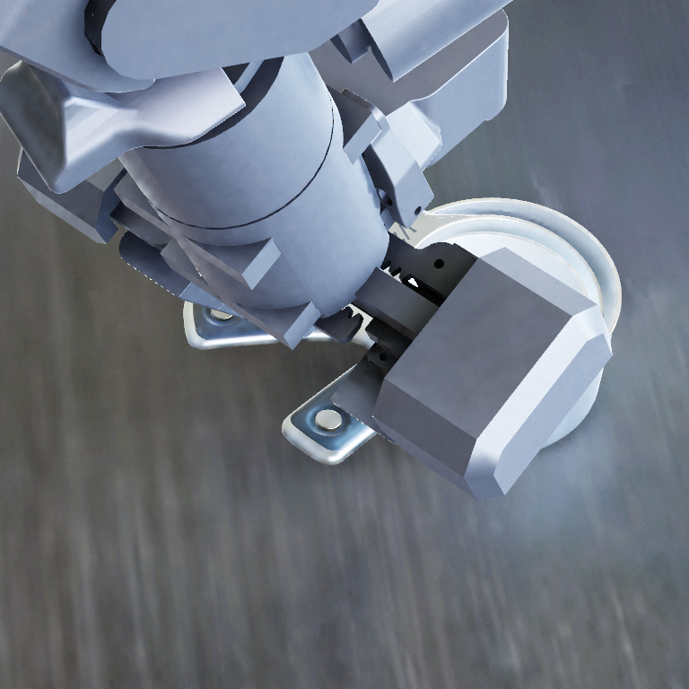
(1) camera to pixel (349, 538) distance pls
A rough figure will do. Write numbers in words.
Solution: ninety-one centimetres
(2) Give me the range from the camera to pixel (340, 594). A rough figure will do. Write numbers in words.
Solution: eighty-nine centimetres
(3) What distance separates pixel (194, 47) from the camera? A rough figure will do. Write numbers in words.
Solution: sixty-two centimetres
(4) How distant is pixel (349, 538) from pixel (665, 595)? A rough figure will do. Write numbers in words.
Solution: eleven centimetres
(5) Is pixel (21, 139) or pixel (143, 296) the nearer one?
Solution: pixel (21, 139)
(6) Tell me the distance from the viewpoint to pixel (232, 562). A rough figure will do. Write numbers in words.
Solution: ninety centimetres
